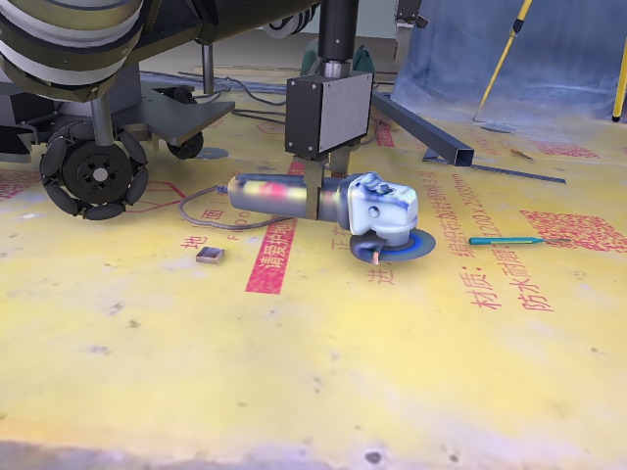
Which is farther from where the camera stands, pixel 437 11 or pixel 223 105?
pixel 437 11

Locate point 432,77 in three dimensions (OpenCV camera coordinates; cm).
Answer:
(41.8, -55.2, 168.9)

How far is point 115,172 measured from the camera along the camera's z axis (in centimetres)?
64.9

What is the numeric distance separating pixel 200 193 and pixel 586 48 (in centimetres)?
152.5

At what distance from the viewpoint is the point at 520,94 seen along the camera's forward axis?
1.664m

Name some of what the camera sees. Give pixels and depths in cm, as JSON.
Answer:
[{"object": "dark grey metal bar", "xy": [406, 118], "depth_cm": 101.5}, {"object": "grey grinding disc", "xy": [202, 156], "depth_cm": 101.2}, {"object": "grey power cord", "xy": [267, 221], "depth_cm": 72.3}]

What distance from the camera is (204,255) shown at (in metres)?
0.613

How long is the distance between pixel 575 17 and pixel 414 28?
529 mm

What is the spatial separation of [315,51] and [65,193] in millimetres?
1394

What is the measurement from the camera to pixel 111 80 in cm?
33.0

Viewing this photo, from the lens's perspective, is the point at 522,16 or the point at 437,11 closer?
the point at 522,16

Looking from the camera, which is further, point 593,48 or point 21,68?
point 593,48

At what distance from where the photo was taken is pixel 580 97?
1.664 meters

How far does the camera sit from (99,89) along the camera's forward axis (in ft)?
1.069

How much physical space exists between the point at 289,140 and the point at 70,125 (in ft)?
0.951

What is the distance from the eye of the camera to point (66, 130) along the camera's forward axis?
610 millimetres

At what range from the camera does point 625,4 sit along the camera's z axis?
1.572m

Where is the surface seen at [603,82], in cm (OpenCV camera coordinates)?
(100.6, -52.8, 166.7)
